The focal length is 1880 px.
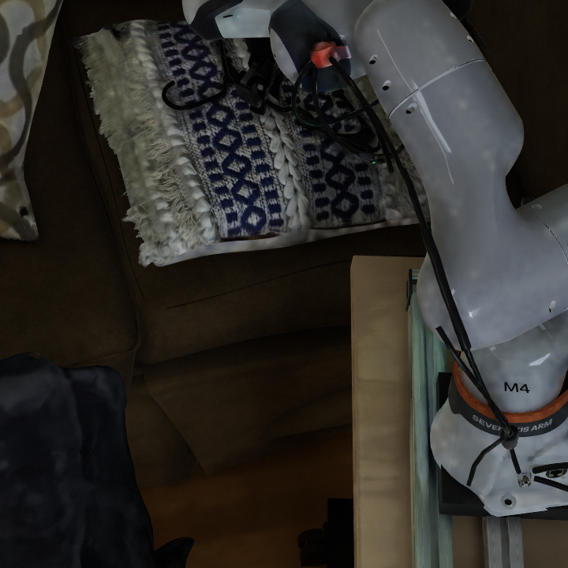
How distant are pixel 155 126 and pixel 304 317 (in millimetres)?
335

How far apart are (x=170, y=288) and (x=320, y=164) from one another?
0.269 m

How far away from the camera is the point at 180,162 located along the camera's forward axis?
99.02 inches

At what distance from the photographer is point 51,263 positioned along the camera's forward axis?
101.99 inches

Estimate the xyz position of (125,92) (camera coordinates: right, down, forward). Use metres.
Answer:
(-0.222, -0.269, 2.641)

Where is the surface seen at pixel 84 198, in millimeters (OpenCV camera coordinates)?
(-285, -123, 2686)

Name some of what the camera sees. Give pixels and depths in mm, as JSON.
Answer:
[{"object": "black coat hanger", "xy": [229, 74], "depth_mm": 2606}]

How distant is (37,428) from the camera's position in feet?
7.011

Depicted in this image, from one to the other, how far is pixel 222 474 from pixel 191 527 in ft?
0.350

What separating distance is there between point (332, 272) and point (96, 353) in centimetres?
34.4

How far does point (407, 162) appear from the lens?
8.398ft

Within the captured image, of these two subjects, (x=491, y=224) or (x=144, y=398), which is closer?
(x=491, y=224)

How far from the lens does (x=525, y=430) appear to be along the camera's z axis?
1.952 meters

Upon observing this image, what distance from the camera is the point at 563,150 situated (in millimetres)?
2639

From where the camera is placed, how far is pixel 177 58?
2639mm

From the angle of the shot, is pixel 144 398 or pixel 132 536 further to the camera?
pixel 144 398

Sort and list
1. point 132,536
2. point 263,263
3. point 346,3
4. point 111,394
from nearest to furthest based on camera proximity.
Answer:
point 346,3
point 111,394
point 132,536
point 263,263

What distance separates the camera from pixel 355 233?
103.54 inches
